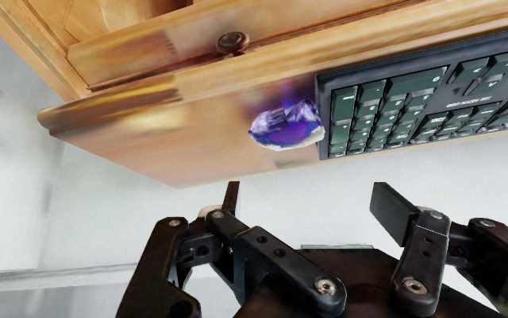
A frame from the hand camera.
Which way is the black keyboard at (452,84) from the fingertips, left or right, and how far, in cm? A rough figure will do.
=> 11 to the right
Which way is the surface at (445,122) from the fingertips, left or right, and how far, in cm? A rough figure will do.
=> 14 to the right
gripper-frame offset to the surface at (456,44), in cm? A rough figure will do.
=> 9 to the right, 9 up, 1 forward
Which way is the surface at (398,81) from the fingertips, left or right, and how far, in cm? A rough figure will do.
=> 7 to the right
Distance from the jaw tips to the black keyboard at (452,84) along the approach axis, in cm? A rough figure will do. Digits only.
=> 3
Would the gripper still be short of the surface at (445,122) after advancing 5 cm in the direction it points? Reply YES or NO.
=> YES.
